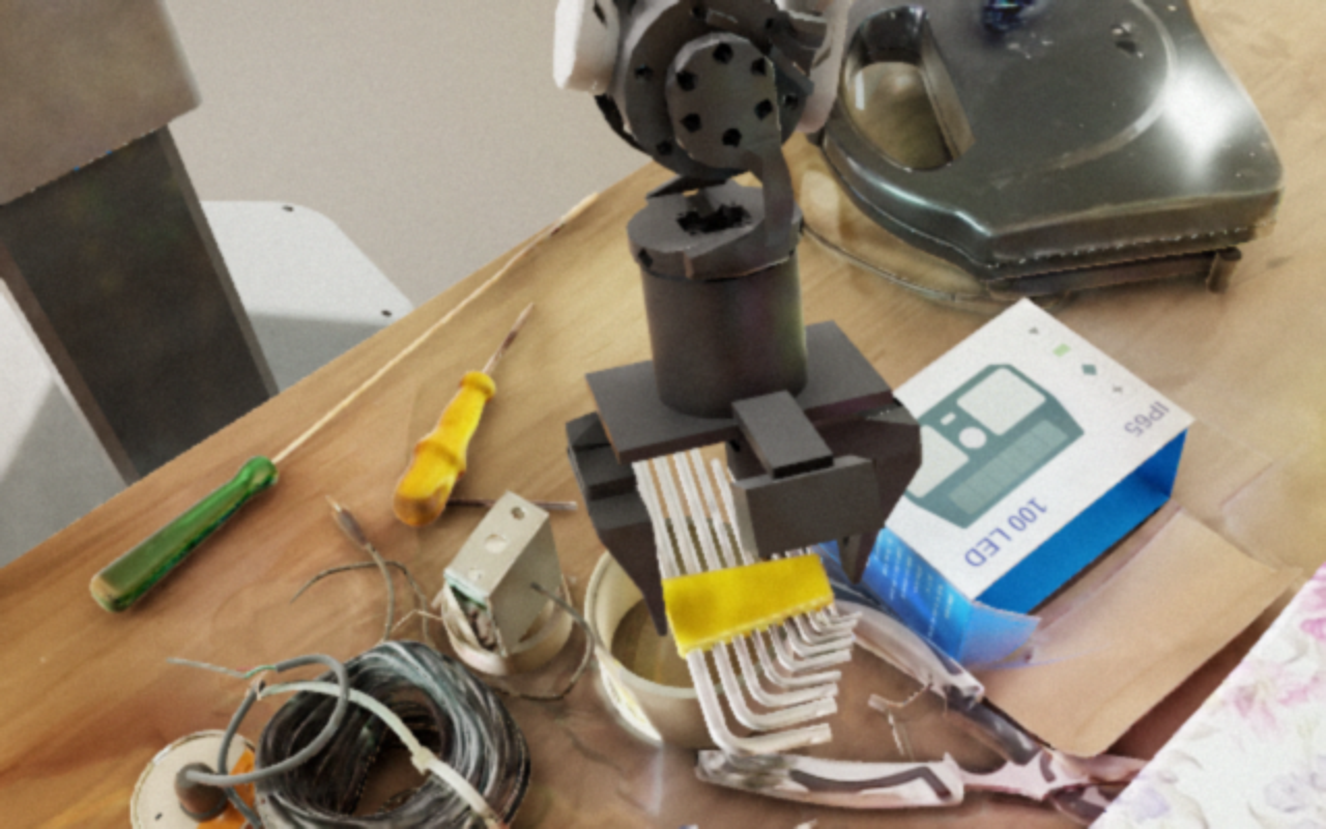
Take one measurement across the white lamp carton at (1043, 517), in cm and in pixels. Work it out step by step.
Physical size ≈ 17.2 cm
Endpoints: (907, 381), (1197, 671)
Apparent size = √((1197 - 907)² + (671 - 381)²) = 410 px
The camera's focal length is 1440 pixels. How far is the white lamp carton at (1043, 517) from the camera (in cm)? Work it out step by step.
Distance = focal length · physical size / apparent size = 1440 · 17.2 / 410 = 60.4 cm
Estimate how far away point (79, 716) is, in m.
0.639
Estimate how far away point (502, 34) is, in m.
2.142
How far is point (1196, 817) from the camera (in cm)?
44.8
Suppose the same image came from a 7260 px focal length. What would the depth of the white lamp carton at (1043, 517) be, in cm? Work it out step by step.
Distance = focal length · physical size / apparent size = 7260 · 17.2 / 410 = 304.6 cm
